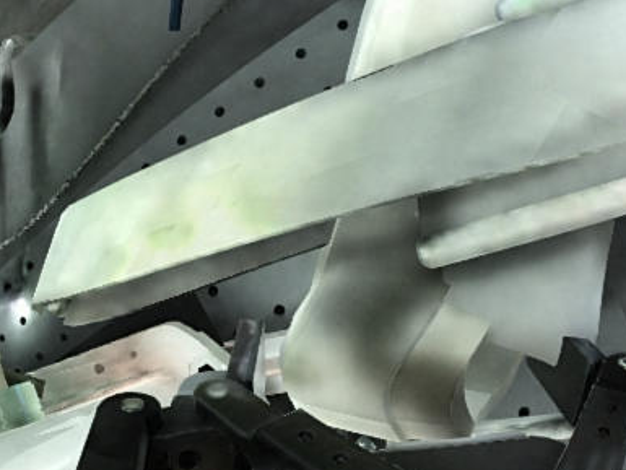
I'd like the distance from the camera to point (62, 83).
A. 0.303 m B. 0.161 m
A
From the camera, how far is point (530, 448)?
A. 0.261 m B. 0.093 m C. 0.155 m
B
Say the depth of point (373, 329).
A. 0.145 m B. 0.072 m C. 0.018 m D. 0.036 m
A
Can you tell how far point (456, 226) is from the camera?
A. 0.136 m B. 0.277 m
A
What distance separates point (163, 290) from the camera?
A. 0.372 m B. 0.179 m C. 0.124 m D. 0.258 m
B
